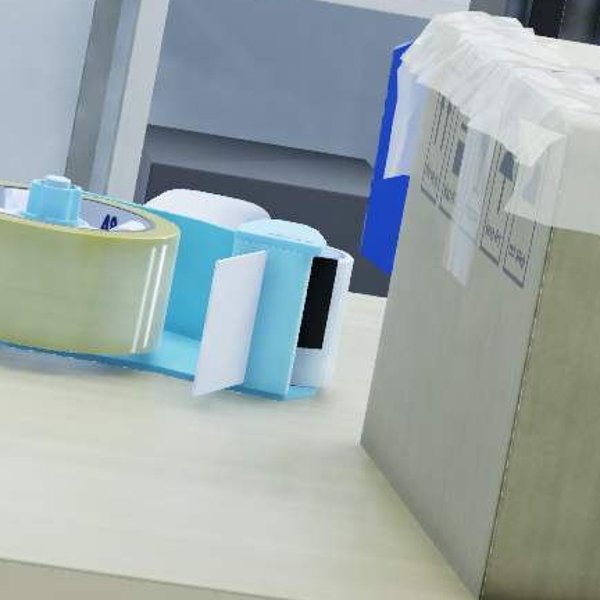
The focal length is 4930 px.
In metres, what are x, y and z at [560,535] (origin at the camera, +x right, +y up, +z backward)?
(0.084, -0.076, -1.589)

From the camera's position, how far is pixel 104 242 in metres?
1.842

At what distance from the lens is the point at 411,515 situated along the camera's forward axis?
1707mm

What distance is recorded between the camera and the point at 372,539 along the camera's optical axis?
5.436 ft

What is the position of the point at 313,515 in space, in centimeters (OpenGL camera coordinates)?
(0.5, -7.3, -167.7)

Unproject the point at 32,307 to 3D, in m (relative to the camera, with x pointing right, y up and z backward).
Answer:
(-0.100, -0.003, -1.841)

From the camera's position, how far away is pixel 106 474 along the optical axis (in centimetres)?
168.2

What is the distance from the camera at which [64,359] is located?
187.5 cm

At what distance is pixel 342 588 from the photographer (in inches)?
62.06

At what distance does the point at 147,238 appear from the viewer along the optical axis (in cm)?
185.6

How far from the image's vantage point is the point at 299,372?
188.4 centimetres

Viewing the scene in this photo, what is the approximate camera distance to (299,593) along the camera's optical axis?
5.110ft
